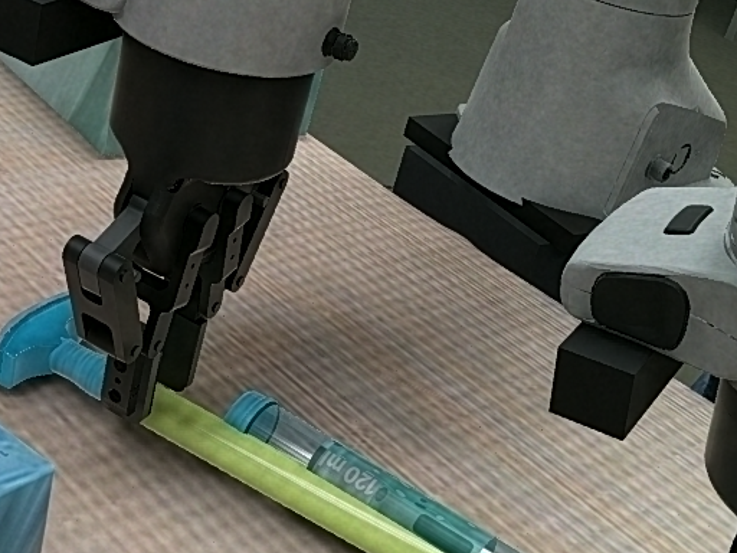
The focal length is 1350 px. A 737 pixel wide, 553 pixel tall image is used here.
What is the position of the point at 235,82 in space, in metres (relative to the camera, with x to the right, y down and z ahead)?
(-0.048, -0.070, 0.481)

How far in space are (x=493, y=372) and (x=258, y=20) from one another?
12.12 inches

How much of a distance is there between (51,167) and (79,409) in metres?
0.236

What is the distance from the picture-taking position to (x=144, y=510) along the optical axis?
550mm

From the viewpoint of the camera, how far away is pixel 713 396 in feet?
3.028

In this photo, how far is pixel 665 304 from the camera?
40.8 centimetres

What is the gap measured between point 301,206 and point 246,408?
0.887ft

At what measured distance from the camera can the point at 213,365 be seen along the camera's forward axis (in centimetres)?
65.5

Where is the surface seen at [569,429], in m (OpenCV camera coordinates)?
(0.101, 0.077, 0.689)

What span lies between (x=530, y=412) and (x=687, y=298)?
0.977 ft

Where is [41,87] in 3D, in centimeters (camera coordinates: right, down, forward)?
(-21.2, -12.3, 86.0)

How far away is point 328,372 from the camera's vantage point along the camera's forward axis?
67.6 cm

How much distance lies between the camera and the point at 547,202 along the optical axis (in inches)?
35.13

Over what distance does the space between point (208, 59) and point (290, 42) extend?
0.097ft

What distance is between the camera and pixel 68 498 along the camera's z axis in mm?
544

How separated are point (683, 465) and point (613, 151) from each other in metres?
0.258

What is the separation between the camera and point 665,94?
0.885m

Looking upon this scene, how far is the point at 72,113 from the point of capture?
2.735 ft
